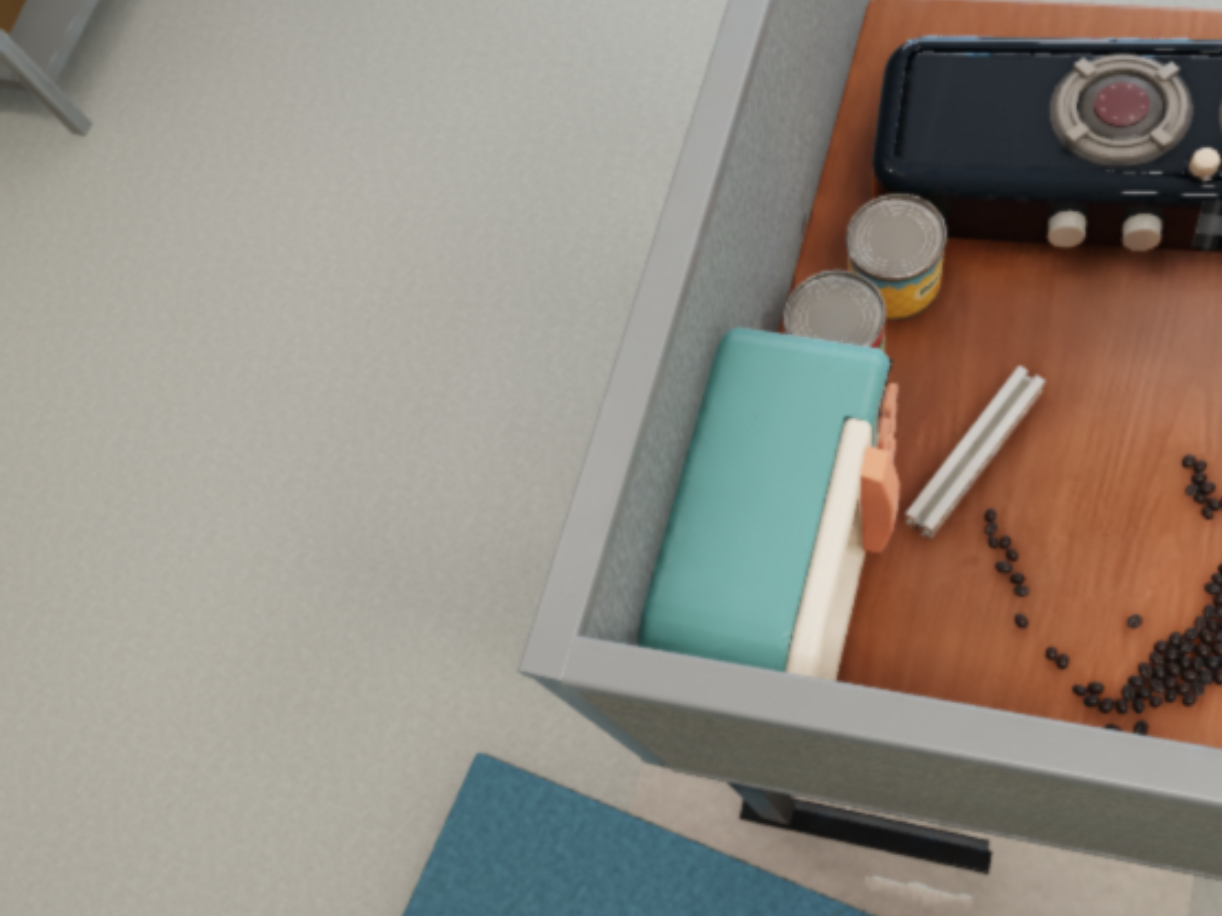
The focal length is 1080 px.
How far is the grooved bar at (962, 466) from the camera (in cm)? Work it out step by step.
Actual size ≈ 13.4 cm
Endpoints: (915, 529), (1030, 378)
Size in pixels = √((1030 - 915)² + (529 - 378)²) = 190 px
Distance from the camera = focal length · actual size / size in pixels = 1080 · 13.4 / 190 = 76.2 cm
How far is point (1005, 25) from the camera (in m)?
0.853
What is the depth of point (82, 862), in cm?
153.2
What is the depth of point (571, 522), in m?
0.515
